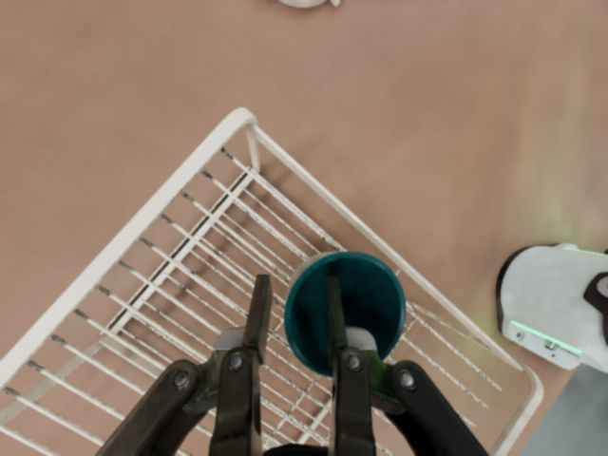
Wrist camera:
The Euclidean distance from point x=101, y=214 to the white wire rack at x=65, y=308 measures 8.1 in.
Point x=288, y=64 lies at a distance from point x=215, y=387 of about 13.9 in.
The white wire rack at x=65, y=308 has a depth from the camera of 4.5 in.
